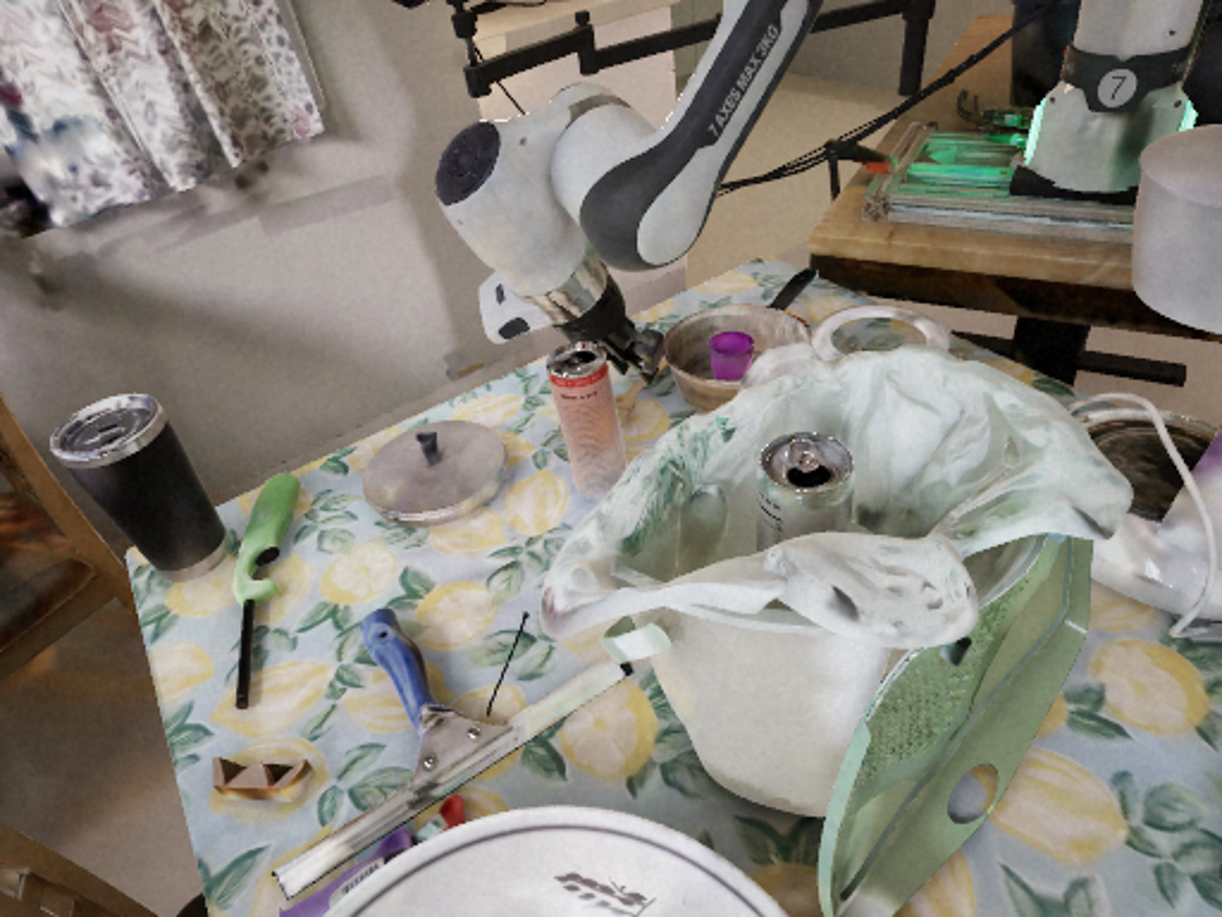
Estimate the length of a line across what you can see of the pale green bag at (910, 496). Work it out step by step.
Physical span ≈ 25.8 cm
Endpoints: (613, 488), (1130, 502)
Span in the image = √((1130 − 613)² + (502 − 488)²) = 517 px
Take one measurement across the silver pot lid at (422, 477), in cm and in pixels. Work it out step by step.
Physical span ≈ 14.9 cm
Endpoints: (365, 496), (505, 450)
Span in the image = √((505 − 365)² + (496 − 450)²) = 147 px
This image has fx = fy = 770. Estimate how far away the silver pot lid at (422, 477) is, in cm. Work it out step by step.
Depth = focal length × physical span ÷ span in the image = 770 × 14.9 ÷ 147 = 78.0 cm
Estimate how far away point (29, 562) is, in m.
1.276
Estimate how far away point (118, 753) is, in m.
1.503
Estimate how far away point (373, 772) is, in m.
0.569
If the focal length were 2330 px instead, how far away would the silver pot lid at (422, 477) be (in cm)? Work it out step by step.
Depth = focal length × physical span ÷ span in the image = 2330 × 14.9 ÷ 147 = 236.2 cm
